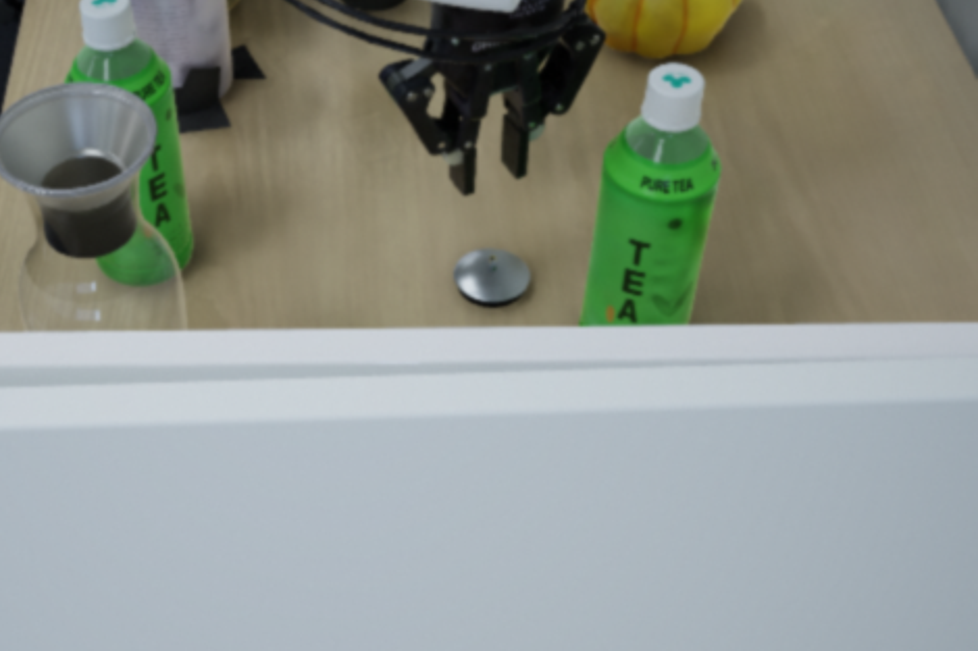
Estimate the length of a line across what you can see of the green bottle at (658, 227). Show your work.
Actual size ≈ 6.4 cm
Edges: (595, 218), (707, 234)
Size in pixels = √((707 − 595)² + (234 − 218)²) = 113 px
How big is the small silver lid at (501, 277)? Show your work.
Actual size ≈ 5.1 cm
Edges: (453, 277), (530, 277)
Size in pixels = 530 − 453 = 77 px
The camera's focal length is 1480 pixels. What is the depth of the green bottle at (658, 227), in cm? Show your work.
Distance = focal length × actual size / size in pixels = 1480 × 6.4 / 113 = 83.8 cm
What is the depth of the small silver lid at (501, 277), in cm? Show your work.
Distance = focal length × actual size / size in pixels = 1480 × 5.1 / 77 = 98.0 cm
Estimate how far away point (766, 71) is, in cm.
114.3
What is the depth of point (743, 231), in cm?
102.0
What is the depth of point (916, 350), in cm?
36.3
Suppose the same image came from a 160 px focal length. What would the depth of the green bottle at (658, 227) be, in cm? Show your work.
Distance = focal length × actual size / size in pixels = 160 × 6.4 / 113 = 9.1 cm
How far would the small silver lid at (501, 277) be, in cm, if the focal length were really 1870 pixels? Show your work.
Distance = focal length × actual size / size in pixels = 1870 × 5.1 / 77 = 123.9 cm
